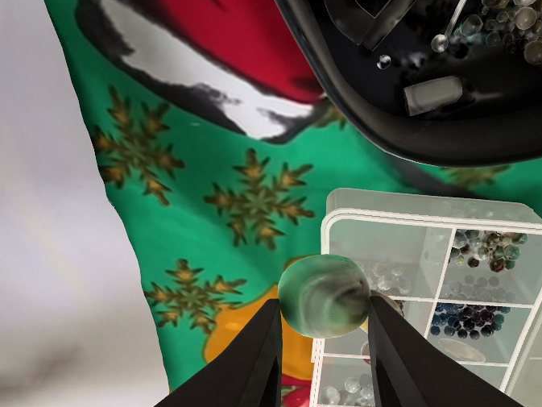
Ignoring sideways offset, the black thread snips are ahead of the fingertips along the gripper's pointing direction by 0.049 metres.
The small grey cap lies to the gripper's right.
The approach-axis offset between the TCP and the small grey cap is 0.062 metres.
Going by the hand-eye camera, the hand must shift toward the small grey cap up.
The lateral shift required before the jaws line up with the black thread snips is 0.010 metres right.
From the hand camera's perspective, the black thread snips are offset from the gripper centerline by 0.068 metres up.
